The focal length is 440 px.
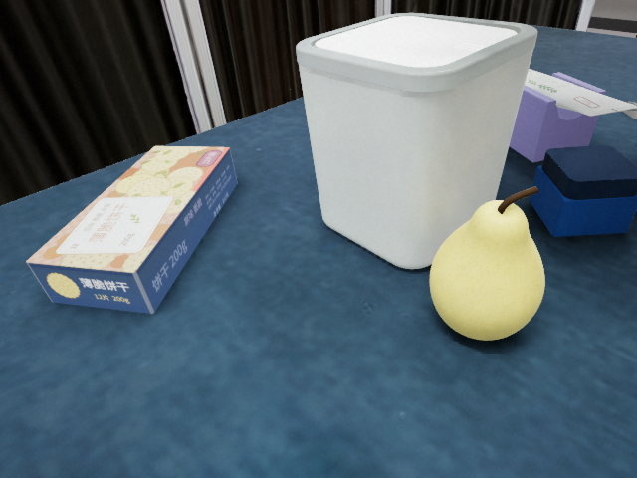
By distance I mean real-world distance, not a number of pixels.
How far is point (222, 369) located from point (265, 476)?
0.082 m

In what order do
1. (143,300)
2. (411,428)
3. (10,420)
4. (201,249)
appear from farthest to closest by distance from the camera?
(201,249), (143,300), (10,420), (411,428)

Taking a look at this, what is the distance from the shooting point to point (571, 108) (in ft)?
1.425

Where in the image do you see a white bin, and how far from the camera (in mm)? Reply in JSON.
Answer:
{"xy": [419, 180], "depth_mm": 307}

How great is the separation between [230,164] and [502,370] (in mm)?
341

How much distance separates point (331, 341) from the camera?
318 millimetres

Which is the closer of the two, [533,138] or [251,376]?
[251,376]

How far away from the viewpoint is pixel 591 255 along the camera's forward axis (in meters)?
0.368

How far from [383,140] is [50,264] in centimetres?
27.2

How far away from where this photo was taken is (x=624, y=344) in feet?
0.973

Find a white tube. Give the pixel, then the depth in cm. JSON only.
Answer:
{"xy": [585, 98], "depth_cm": 44.0}

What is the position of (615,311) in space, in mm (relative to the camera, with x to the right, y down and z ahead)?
(218, 53, 319)

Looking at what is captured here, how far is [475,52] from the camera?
282mm

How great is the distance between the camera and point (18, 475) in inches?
10.14

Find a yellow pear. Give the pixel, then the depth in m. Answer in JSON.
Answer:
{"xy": [484, 256], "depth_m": 0.259}

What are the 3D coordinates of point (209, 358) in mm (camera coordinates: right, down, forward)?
(-79, 86, 314)

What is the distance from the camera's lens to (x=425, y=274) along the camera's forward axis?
0.366 metres

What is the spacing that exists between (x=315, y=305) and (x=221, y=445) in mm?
124

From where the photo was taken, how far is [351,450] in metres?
0.254

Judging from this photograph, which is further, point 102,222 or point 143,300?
point 102,222

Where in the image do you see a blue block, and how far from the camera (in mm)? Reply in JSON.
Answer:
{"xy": [575, 200], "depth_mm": 366}
